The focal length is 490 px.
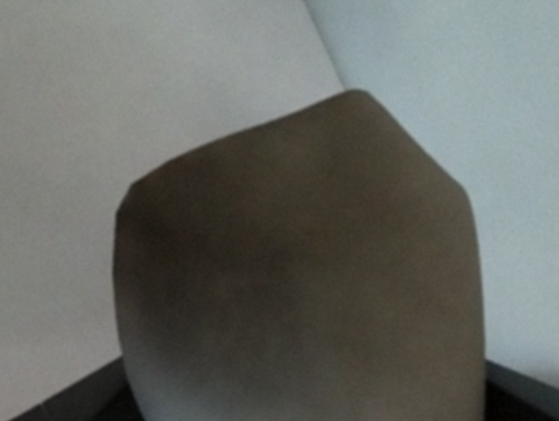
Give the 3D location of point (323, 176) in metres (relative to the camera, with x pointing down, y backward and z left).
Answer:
(-0.005, -0.076, -0.006)

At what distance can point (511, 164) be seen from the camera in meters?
0.252

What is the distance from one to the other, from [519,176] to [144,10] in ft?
0.678

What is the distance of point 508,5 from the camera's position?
23.4cm

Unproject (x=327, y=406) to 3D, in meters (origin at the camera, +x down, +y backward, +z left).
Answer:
(0.025, -0.060, -0.006)

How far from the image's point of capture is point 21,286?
0.186 m

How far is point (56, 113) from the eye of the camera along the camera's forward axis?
0.217m

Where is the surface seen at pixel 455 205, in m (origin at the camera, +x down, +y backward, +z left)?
(0.000, -0.096, -0.032)

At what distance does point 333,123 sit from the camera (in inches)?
3.97

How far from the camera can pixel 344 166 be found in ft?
0.265

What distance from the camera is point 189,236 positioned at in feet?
0.204

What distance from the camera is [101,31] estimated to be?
242 mm

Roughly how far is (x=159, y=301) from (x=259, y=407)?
0.018 metres

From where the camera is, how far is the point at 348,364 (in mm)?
61

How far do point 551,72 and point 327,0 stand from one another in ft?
0.460
